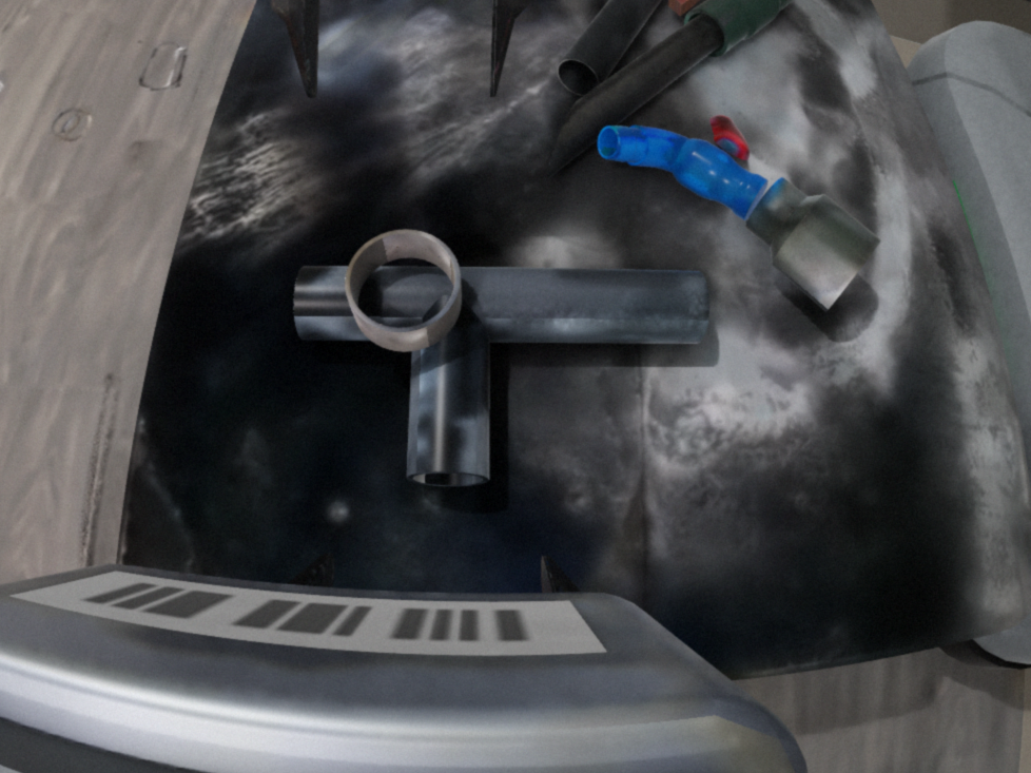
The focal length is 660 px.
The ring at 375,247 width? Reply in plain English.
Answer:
I'd put it at 43 mm.
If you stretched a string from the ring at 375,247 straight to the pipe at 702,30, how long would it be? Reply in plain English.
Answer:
It's about 237 mm.
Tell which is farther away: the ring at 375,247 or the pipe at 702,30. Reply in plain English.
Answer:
The pipe lies farther out.
